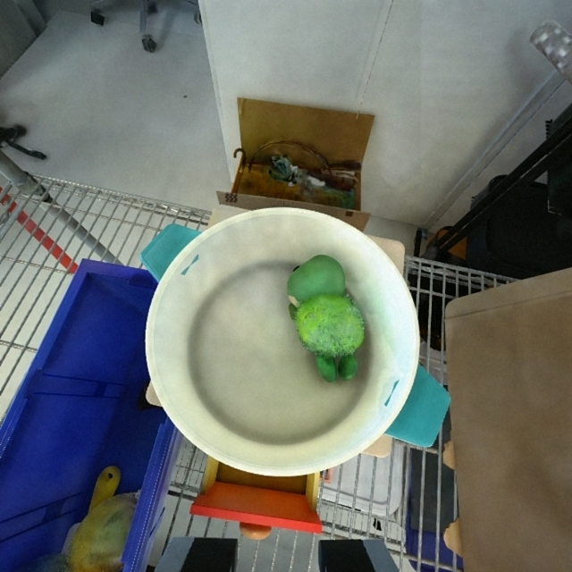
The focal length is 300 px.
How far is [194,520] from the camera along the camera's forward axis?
0.92 metres

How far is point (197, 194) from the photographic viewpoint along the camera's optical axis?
136.6 cm

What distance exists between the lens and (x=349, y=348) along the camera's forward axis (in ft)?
0.56

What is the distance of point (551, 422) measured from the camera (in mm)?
295

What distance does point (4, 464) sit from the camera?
244 mm

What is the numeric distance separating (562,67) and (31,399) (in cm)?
93.4

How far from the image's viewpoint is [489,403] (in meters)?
0.35

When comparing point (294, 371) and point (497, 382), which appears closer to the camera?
point (294, 371)

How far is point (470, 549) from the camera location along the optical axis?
0.33 metres

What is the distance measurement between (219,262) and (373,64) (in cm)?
87.8

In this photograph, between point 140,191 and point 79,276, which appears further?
point 140,191

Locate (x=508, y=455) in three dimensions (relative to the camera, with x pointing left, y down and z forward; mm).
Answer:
(-240, 183, 320)

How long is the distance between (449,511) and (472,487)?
428 mm

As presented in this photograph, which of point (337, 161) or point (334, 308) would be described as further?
point (337, 161)

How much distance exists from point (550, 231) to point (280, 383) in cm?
96.3

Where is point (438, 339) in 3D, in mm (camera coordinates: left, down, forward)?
(-388, 136, 755)

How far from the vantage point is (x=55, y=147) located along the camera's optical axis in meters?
1.43
